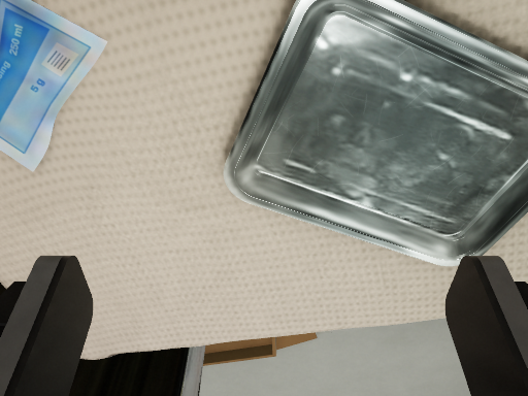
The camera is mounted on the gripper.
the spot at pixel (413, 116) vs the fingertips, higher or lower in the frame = higher
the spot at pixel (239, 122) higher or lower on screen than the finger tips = higher
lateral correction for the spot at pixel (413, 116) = right
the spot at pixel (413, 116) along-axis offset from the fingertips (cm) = 25
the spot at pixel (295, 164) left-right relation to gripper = right
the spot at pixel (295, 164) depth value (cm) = 41
